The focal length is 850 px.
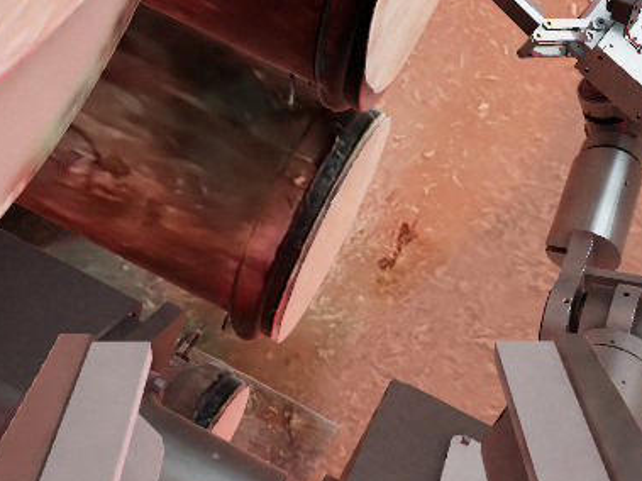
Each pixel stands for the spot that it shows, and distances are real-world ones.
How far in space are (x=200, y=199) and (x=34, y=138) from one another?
0.852m

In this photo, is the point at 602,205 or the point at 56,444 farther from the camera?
the point at 602,205

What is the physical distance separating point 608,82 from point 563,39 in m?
0.064

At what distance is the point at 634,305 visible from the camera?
81.2 cm

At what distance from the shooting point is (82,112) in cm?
117.0

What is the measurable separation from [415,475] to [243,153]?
0.700 metres

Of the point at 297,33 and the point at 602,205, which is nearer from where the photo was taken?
the point at 297,33

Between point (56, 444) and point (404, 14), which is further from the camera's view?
point (404, 14)

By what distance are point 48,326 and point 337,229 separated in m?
0.790

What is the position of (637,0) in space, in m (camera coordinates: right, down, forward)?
(0.277, -0.209, 0.755)

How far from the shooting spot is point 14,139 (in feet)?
0.946

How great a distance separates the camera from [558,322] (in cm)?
83.4

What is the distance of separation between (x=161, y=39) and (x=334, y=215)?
35.3 centimetres

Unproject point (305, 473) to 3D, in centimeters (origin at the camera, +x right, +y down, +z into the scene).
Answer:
(-3.1, 46.8, 167.7)

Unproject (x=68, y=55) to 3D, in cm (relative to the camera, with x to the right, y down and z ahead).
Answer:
(-8.7, -6.4, 29.5)

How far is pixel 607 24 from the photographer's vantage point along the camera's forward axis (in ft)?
2.604

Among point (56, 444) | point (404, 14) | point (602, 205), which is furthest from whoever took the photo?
point (602, 205)

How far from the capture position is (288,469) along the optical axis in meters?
1.675

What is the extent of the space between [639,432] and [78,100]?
27.4cm

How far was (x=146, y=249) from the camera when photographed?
1225mm

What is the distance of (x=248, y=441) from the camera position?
169.4cm

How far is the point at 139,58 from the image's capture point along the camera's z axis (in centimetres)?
119.0

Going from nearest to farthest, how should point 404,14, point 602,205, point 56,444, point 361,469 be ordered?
point 56,444
point 361,469
point 404,14
point 602,205
